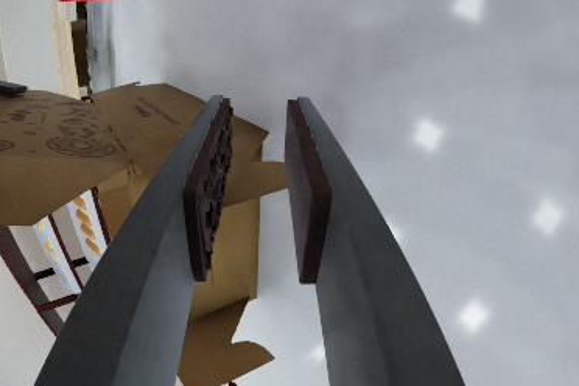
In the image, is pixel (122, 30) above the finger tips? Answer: Yes
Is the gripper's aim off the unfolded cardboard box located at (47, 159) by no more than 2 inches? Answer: No
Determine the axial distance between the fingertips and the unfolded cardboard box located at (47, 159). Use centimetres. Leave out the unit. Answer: 0.6
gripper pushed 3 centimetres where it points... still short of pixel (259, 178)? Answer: No
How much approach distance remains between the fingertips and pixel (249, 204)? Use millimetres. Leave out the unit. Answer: 62
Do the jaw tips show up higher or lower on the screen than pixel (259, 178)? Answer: Higher
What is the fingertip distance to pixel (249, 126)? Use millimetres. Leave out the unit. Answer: 77
